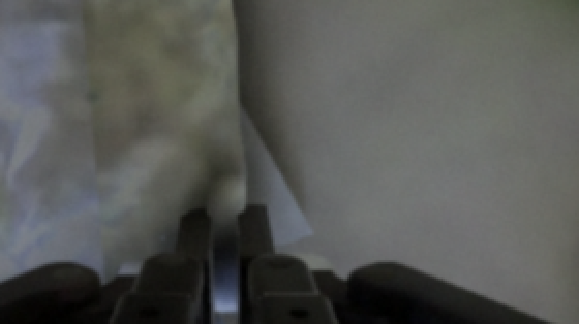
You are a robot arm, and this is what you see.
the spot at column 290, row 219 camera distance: 8.7 in.
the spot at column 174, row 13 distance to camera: 6.9 in.
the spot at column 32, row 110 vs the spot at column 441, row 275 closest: The spot at column 32, row 110.
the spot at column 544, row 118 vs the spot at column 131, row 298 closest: The spot at column 131, row 298.
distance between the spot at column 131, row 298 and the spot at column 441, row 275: 5.0 in.
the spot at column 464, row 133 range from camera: 8.7 in.
